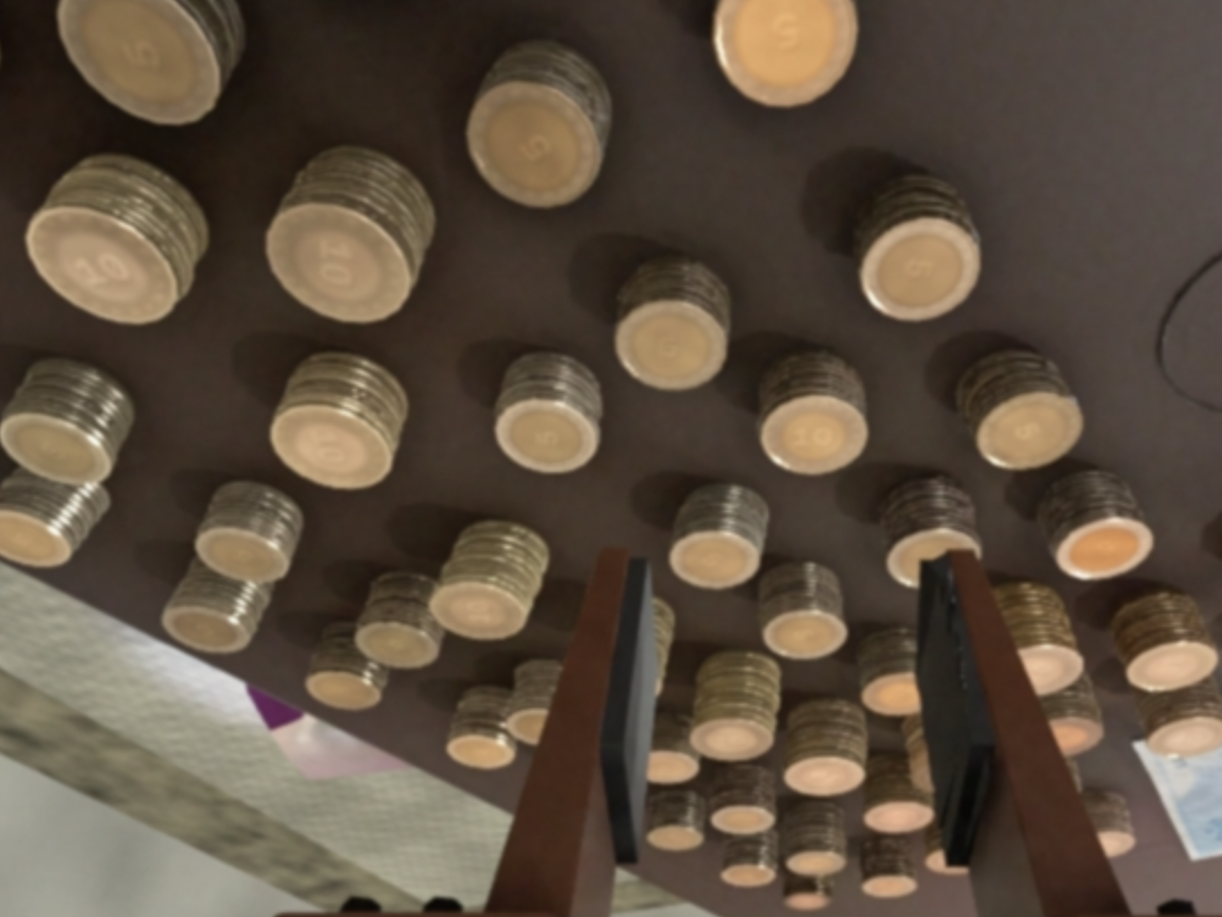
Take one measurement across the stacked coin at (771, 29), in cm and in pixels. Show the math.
Physical size ≈ 2.5 cm
Edges: (712, 29), (858, 29)
Apparent size = 858 - 712 = 146 px
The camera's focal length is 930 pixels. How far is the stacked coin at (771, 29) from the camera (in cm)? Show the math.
Depth = focal length · physical size / apparent size = 930 · 2.5 / 146 = 15.9 cm
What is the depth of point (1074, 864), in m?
0.097
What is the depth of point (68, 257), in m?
0.187
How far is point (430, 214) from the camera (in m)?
0.202
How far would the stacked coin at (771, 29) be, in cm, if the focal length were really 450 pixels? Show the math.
Depth = focal length · physical size / apparent size = 450 · 2.5 / 146 = 7.7 cm
